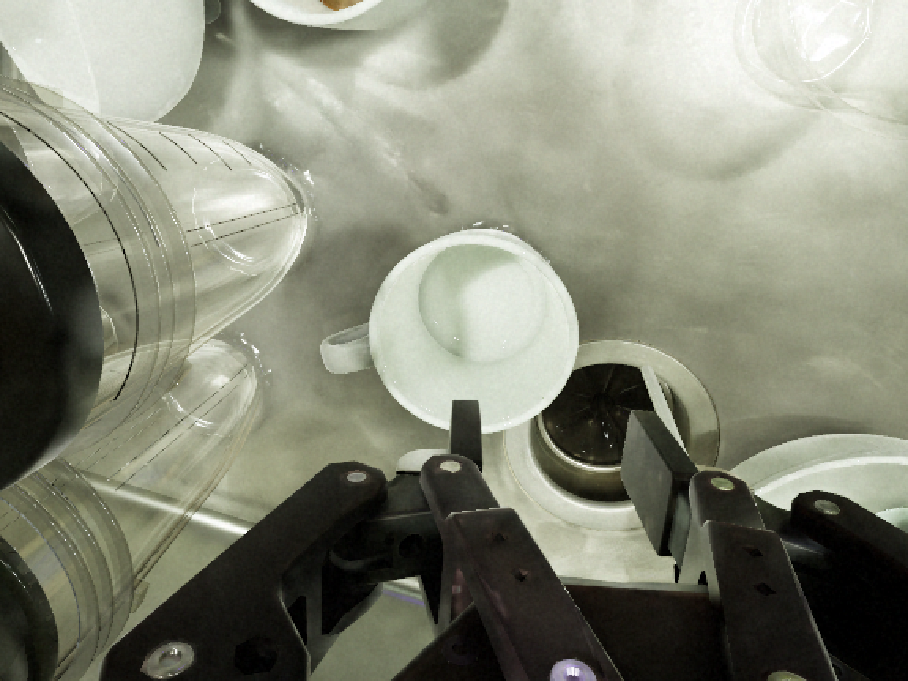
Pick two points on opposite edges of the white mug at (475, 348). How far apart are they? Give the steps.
Actual span ~ 8.8 cm
Edge pixels: (392, 269), (540, 411)
Apparent span = sqrt((540 - 392)**2 + (411 - 269)**2) = 205 px
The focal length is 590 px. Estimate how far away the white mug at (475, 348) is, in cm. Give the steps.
Depth = focal length * actual span / apparent span = 590 * 8.8 / 205 = 25.3 cm
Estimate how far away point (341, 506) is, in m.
0.105
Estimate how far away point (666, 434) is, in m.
0.150
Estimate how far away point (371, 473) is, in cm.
11.7
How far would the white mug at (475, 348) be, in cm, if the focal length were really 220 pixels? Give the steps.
Depth = focal length * actual span / apparent span = 220 * 8.8 / 205 = 9.4 cm
